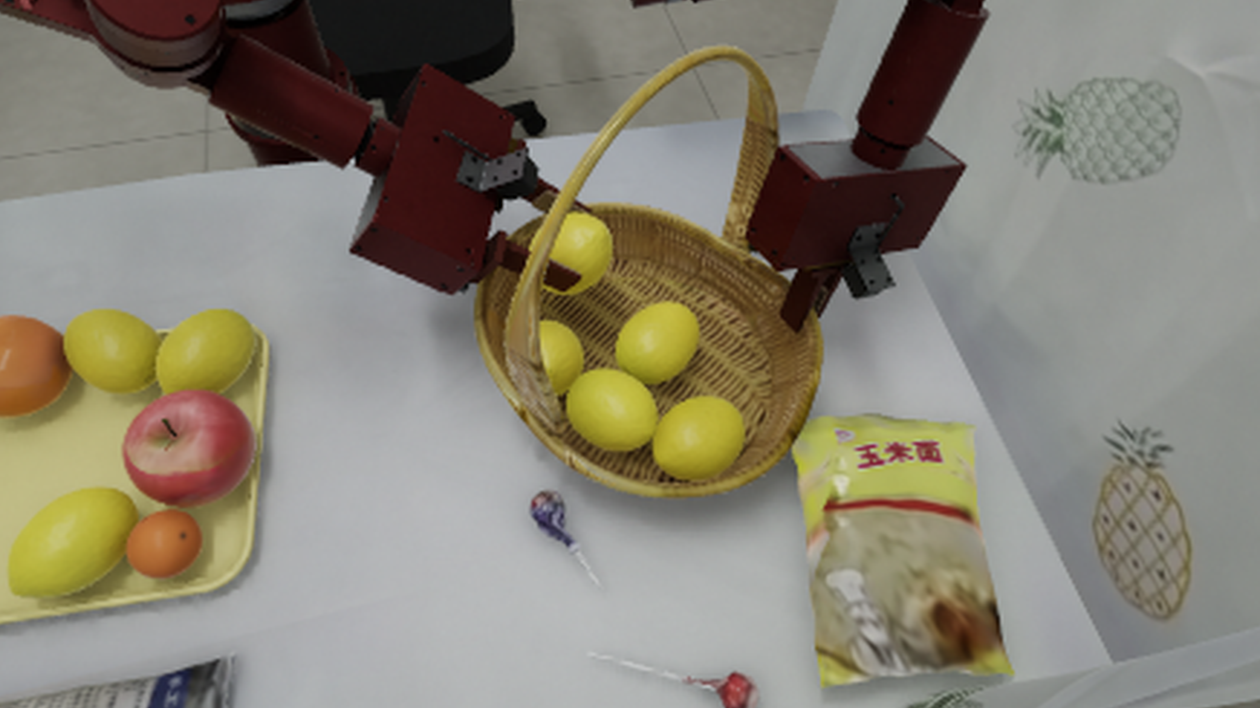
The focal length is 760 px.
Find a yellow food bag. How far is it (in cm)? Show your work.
Pixel: (859, 481)
Endpoints: (885, 416), (915, 673)
Apparent span = sqrt((915 - 885)**2 + (673 - 416)**2) = 259 px
Physical span ~ 18.5 cm
Distance from the camera = focal length * physical span / apparent span = 760 * 18.5 / 259 = 54.3 cm
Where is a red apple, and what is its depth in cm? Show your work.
Pixel: (163, 446)
Endpoints: (147, 407), (231, 491)
Apparent span = sqrt((231 - 147)**2 + (491 - 407)**2) = 119 px
Physical span ~ 8.0 cm
Distance from the camera = focal length * physical span / apparent span = 760 * 8.0 / 119 = 51.1 cm
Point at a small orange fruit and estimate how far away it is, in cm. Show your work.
Pixel: (174, 538)
Endpoints: (164, 508), (164, 577)
Apparent span = 577 - 508 = 69 px
Physical span ~ 4.5 cm
Distance from the camera = focal length * physical span / apparent span = 760 * 4.5 / 69 = 49.6 cm
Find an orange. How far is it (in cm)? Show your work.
Pixel: (15, 354)
Endpoints: (7, 315), (7, 419)
Apparent span = 419 - 315 = 104 px
Physical span ~ 7.6 cm
Distance from the camera = focal length * physical span / apparent span = 760 * 7.6 / 104 = 55.5 cm
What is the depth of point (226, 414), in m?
0.53
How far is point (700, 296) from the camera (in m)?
0.68
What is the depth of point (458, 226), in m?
0.49
